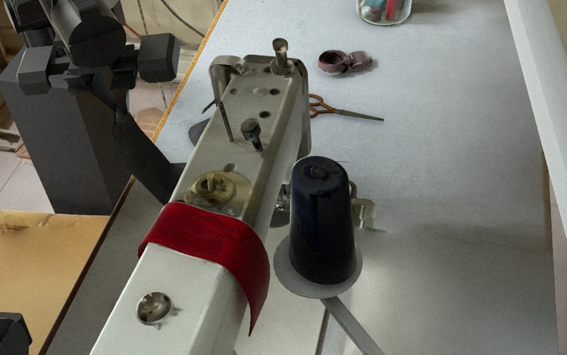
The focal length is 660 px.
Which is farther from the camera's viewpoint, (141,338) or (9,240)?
(9,240)

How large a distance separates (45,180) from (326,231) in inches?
34.20

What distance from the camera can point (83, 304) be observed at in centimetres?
80.3

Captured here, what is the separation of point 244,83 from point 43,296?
63.7 centimetres

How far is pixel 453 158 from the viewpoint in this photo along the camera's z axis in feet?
3.109

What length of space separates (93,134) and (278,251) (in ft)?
2.070

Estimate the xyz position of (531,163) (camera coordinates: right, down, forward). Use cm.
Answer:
(34.9, -1.9, 93.5)

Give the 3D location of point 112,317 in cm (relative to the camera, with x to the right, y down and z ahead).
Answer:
(-13.2, 10.8, 51.3)

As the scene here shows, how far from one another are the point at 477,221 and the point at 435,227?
57 mm

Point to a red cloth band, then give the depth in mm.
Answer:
[227, 247], 552 mm

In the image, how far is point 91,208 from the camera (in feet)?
4.348

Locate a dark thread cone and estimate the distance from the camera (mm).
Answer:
(324, 178), 559 mm

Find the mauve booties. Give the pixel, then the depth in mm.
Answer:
[362,61], 1085 mm

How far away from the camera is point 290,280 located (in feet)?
2.107

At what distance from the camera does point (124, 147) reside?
851 mm

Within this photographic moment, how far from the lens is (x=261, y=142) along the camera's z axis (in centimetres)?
64.4

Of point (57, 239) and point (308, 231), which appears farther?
point (57, 239)

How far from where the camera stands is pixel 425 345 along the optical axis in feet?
2.460

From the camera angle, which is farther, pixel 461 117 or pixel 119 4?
pixel 461 117

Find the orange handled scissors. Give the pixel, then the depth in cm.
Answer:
(331,109), 101.8 cm

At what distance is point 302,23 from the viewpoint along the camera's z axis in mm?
1191
